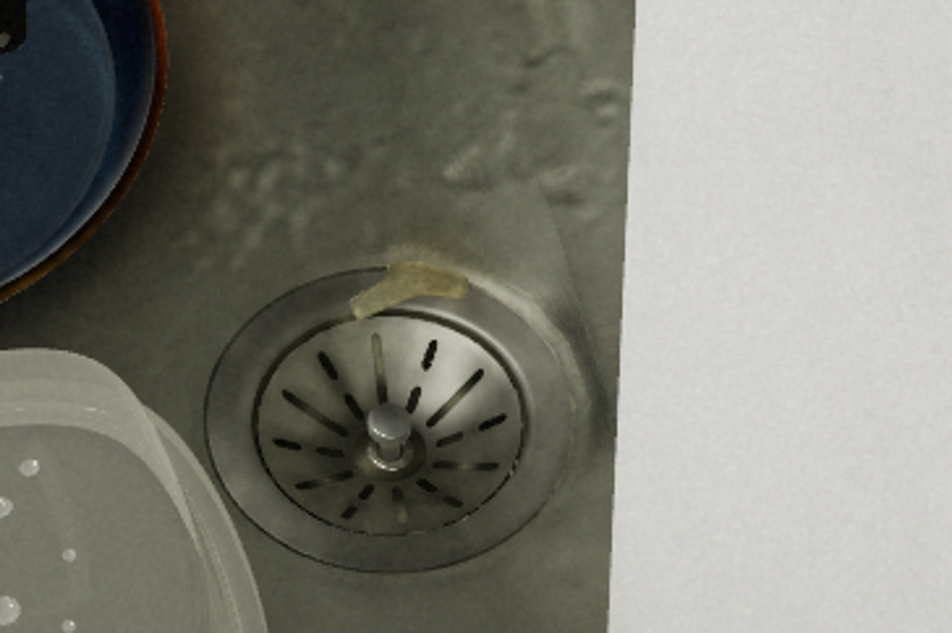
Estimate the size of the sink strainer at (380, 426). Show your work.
True span ≈ 8.3 cm
Edges: (256, 426), (522, 426)
Span in the image = 522 − 256 = 266 px
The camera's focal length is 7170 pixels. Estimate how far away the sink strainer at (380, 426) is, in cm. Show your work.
Distance from the camera = focal length × true span ÷ span in the image = 7170 × 8.3 ÷ 266 = 223.7 cm
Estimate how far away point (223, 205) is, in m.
2.28
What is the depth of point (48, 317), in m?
2.26
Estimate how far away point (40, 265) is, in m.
2.23
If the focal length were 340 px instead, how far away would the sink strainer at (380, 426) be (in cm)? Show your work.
Distance from the camera = focal length × true span ÷ span in the image = 340 × 8.3 ÷ 266 = 10.6 cm
